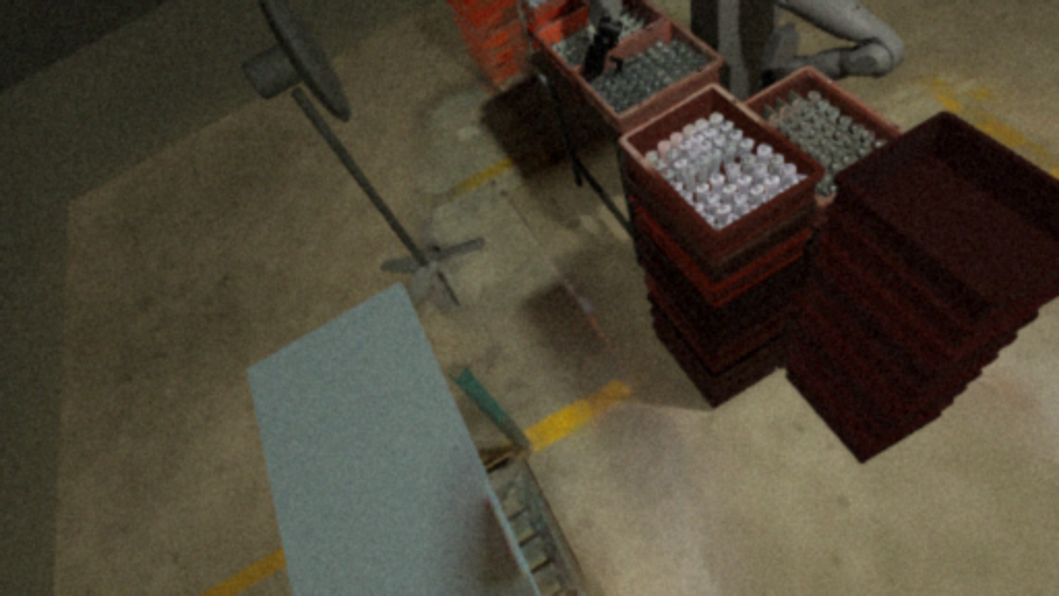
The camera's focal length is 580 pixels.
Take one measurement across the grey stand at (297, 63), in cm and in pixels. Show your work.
Actual span: about 27.9 cm
Opposite edges: (256, 91), (322, 48)
Span in the image = sqrt((322 - 256)^2 + (91 - 48)^2) = 79 px
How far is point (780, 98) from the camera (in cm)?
175.2
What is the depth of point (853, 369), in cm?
180.5
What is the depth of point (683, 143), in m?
1.568
